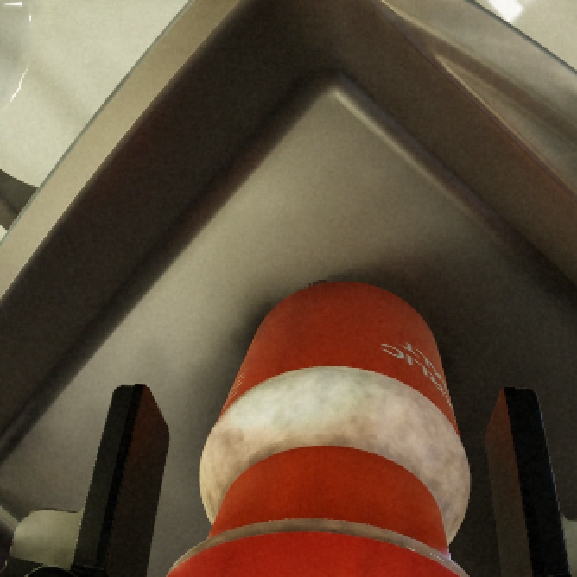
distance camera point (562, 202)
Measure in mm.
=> 105 mm
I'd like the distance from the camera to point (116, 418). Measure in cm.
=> 11.2 cm
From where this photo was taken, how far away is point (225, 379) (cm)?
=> 16.7 cm
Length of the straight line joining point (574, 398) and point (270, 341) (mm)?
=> 87 mm
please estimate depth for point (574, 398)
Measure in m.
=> 0.158 m
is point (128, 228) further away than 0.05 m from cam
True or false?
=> true
